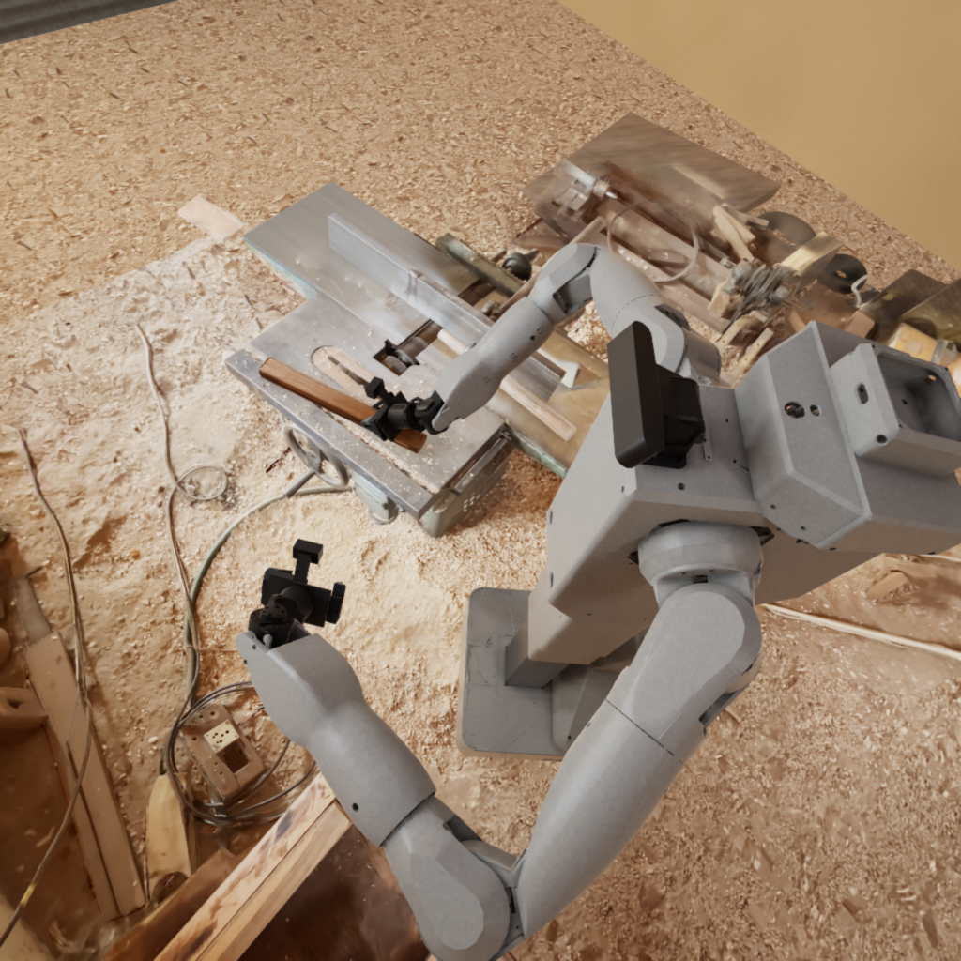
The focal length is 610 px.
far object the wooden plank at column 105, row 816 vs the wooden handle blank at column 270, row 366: The wooden plank
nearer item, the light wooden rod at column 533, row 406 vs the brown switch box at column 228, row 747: The light wooden rod
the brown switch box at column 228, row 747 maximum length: 0.9 feet
